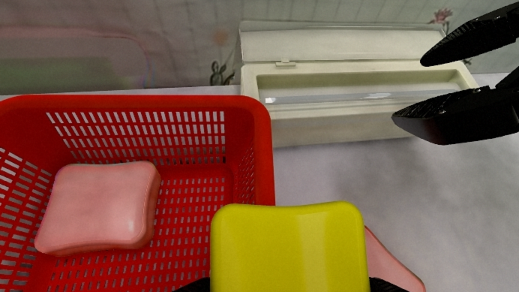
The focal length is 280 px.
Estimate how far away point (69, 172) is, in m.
0.288
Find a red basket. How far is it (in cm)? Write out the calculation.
Location: (25, 140)
Opposite edges: (4, 196), (275, 196)
Size in pixels = 275 - 4 = 271 px
Real size ~ 24.3 cm
Distance = focal length * real size / size in pixels = 280 * 24.3 / 271 = 25.1 cm
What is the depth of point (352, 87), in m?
0.378
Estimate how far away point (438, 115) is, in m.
0.191
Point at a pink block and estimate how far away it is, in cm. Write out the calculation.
Location: (85, 196)
Opposite edges: (95, 164), (99, 250)
Size in pixels = sqrt((99 - 95)**2 + (250 - 164)**2) = 86 px
Real size ~ 8.8 cm
Distance = focal length * real size / size in pixels = 280 * 8.8 / 86 = 28.7 cm
